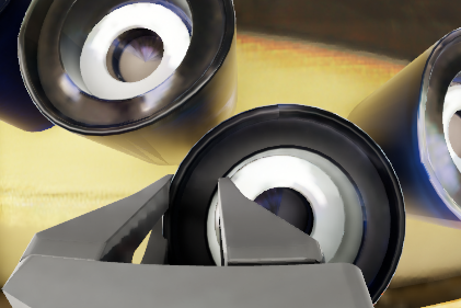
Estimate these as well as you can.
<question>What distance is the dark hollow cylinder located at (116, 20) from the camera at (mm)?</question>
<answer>166 mm</answer>
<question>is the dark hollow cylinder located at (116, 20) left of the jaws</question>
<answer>yes</answer>
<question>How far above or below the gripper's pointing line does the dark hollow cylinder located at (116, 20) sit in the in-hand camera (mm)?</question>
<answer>up 60 mm</answer>
